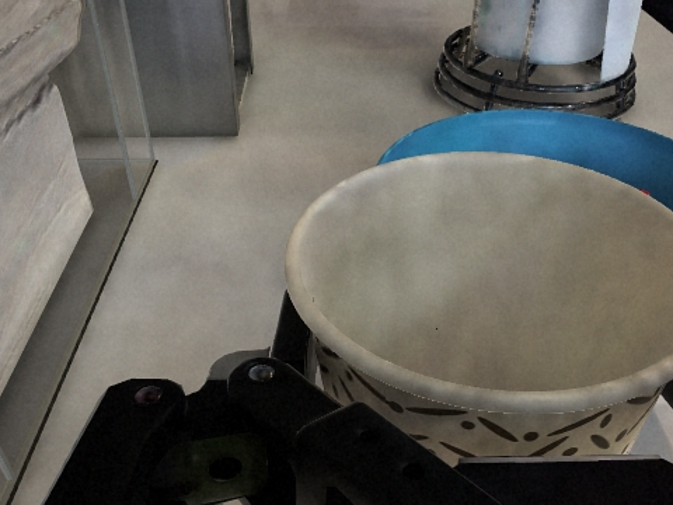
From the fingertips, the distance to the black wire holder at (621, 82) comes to 403 millimetres.
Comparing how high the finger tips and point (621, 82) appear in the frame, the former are lower.
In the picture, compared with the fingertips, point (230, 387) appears lower.
